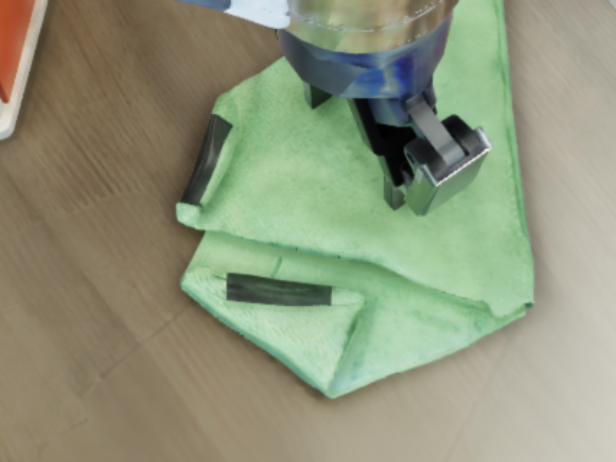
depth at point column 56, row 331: 92.5 cm
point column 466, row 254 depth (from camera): 92.3 cm
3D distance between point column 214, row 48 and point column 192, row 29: 1.5 cm
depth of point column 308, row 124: 94.9 cm
